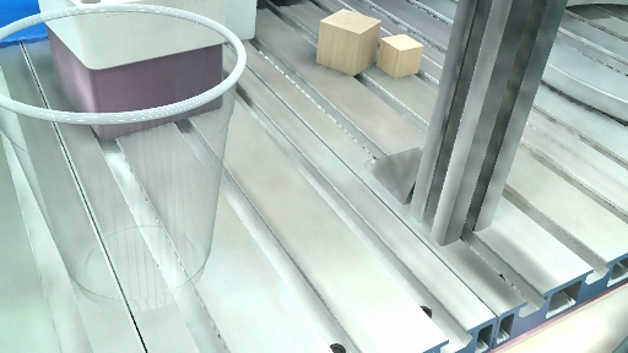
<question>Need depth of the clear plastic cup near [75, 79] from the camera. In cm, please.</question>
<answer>It's roughly 20.2 cm from the lens.</answer>
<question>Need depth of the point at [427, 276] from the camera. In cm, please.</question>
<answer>It's roughly 23.0 cm from the lens.</answer>
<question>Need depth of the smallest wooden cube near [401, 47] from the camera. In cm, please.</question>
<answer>It's roughly 36.0 cm from the lens.</answer>
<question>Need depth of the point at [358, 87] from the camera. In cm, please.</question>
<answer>It's roughly 35.5 cm from the lens.</answer>
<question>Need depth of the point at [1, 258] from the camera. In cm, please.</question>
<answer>It's roughly 21.9 cm from the lens.</answer>
